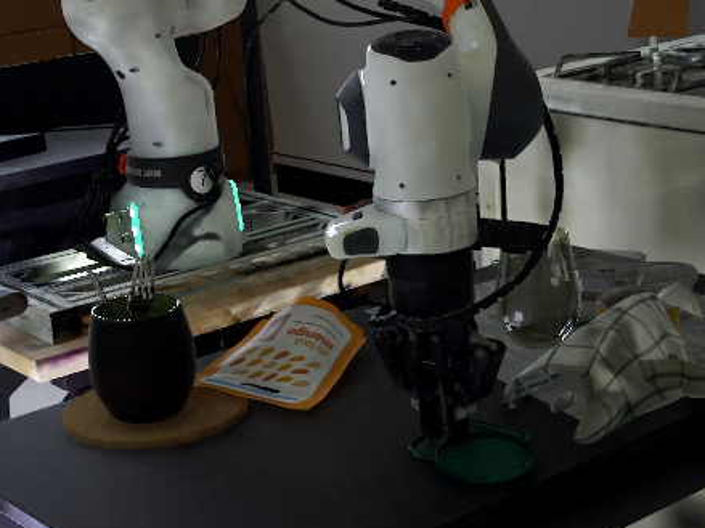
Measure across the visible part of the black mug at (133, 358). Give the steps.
Real size ≈ 10.3 cm
Edges: (88, 361), (195, 356)
Size in pixels = √((195 - 88)² + (361 - 356)²) = 107 px
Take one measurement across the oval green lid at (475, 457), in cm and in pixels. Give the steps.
Real size ≈ 8.6 cm
Edges: (435, 457), (533, 457)
Size in pixels = 533 - 435 = 98 px
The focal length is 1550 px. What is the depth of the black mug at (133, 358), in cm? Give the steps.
Distance from the camera = focal length × real size / size in pixels = 1550 × 10.3 / 107 = 149.2 cm
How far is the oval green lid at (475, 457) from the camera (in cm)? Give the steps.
Distance from the camera = focal length × real size / size in pixels = 1550 × 8.6 / 98 = 136.0 cm
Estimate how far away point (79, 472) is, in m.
1.421
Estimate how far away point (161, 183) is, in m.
1.914
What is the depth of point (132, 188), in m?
1.956
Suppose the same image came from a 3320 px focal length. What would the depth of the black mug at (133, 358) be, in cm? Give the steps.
Distance from the camera = focal length × real size / size in pixels = 3320 × 10.3 / 107 = 319.6 cm
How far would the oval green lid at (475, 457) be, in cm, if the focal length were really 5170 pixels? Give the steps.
Distance from the camera = focal length × real size / size in pixels = 5170 × 8.6 / 98 = 453.7 cm
